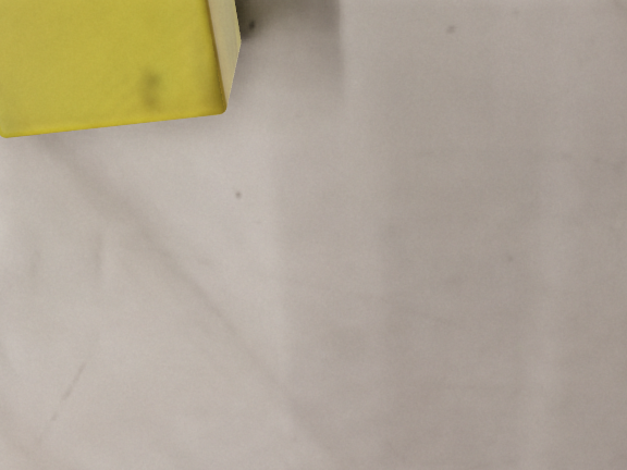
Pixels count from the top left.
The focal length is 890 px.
Is it more than 0.3 metres from the camera to the spot at pixel [148, 441]?
no
how far is it the spot at pixel [568, 365] to the spot at pixel [148, 441]
[metres] Round it. Digits only.
0.08
From the camera, how far is the spot at pixel [568, 365]? [metres] Round it. Digits only.
0.17
Please tell me the depth of the spot at pixel [515, 257] as seen from the camera. [metres] Round it. Digits only.
0.16
Along the viewing direction, how far away is the spot at pixel [230, 254]? [metres] Round it. Digits only.
0.16
Work out how far the spot at pixel [21, 432] is from the camera's viewpoint. [metres] Round it. Digits only.
0.18
